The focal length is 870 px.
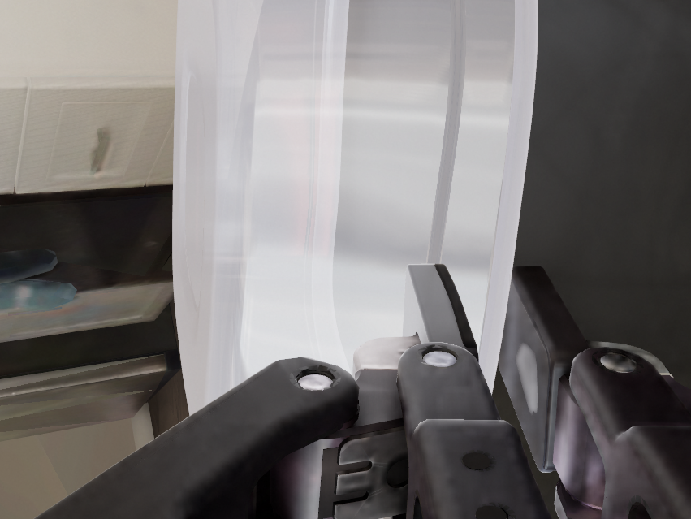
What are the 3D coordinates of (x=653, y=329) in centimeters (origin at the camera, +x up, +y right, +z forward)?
(-1.5, 6.8, 19.2)

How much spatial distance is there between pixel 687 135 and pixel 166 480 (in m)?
0.131

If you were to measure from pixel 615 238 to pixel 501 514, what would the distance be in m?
0.127

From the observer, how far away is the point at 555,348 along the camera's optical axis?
134 mm

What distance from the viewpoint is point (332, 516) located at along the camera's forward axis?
11.9 centimetres

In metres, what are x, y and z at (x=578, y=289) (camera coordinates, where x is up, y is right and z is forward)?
(-0.007, 0.057, 0.212)

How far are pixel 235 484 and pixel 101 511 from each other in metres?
0.016

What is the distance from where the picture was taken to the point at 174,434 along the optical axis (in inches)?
4.07

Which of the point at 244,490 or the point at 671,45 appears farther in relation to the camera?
the point at 671,45

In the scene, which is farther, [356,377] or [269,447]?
[356,377]

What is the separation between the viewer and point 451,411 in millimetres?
110

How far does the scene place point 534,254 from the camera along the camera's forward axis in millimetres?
225

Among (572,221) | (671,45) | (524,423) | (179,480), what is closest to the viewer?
(179,480)

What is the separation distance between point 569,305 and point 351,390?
113 millimetres

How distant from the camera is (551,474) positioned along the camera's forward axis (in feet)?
0.752

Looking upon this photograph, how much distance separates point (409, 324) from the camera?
161 mm

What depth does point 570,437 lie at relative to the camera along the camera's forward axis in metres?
0.129

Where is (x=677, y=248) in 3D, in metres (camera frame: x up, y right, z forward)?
(0.002, 0.070, 0.183)

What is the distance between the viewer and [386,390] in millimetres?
126

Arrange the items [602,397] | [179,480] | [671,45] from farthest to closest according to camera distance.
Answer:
1. [671,45]
2. [602,397]
3. [179,480]

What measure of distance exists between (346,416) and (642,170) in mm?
106

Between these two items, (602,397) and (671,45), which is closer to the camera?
(602,397)
